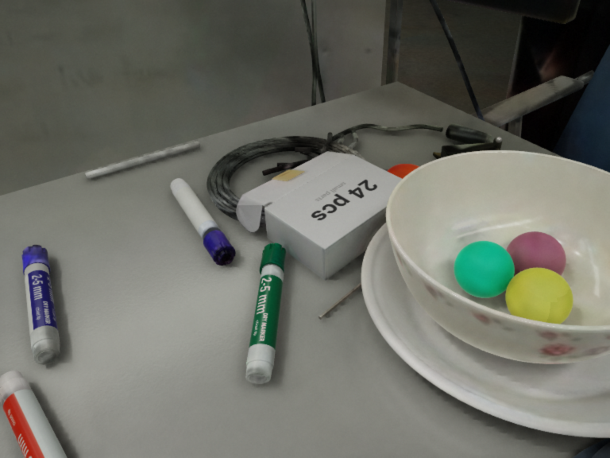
Query: Give me the range from the camera to the white box @ column 333, row 199. Give it in centimetres. Round it. Tell me briefly.
Result: About 41 cm.
Query: Need depth of the green ball @ column 481, row 266 from the camera. Give it in centimetres. Round it. Tell me briefly.
Result: Somewhere near 32 cm.
Query: Which is at a greater distance from the camera, the coiled black cable @ column 256, row 149 or the green marker @ column 264, row 307? Answer in a sentence.
Result: The more distant is the coiled black cable.
